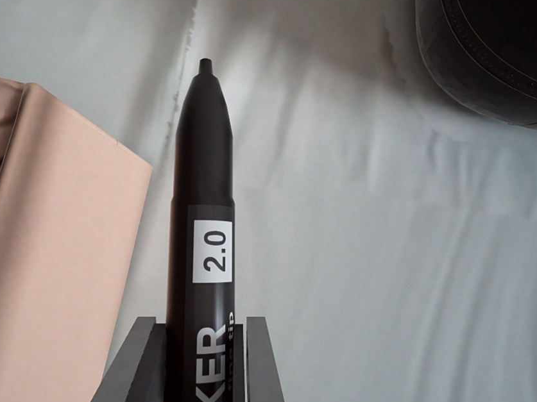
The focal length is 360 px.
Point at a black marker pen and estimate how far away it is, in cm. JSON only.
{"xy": [194, 394], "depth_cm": 6.9}
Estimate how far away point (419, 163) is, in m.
0.21
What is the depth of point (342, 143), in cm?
21.7
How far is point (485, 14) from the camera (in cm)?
14.9
